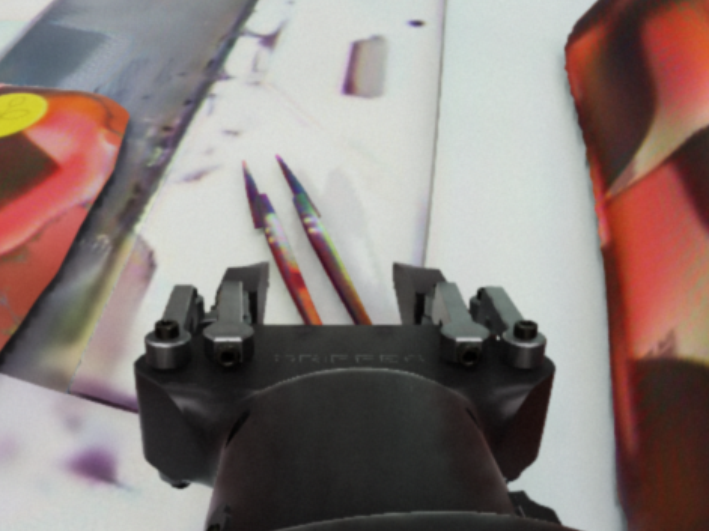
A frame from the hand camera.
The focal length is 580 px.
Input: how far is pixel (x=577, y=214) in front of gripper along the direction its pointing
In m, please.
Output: 0.020
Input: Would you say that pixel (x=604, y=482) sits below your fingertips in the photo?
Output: yes
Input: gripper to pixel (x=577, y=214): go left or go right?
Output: right
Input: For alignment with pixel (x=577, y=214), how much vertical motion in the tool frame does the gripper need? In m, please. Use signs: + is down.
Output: -0.020
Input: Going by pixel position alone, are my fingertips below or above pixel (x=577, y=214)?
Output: below
